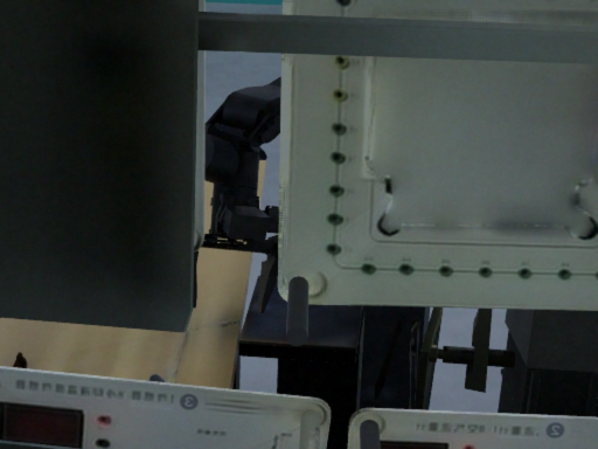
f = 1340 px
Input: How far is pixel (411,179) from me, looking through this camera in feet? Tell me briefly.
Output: 3.7 ft.
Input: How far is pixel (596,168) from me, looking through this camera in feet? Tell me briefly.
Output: 3.7 ft.
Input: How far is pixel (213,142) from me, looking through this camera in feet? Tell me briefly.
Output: 5.4 ft.
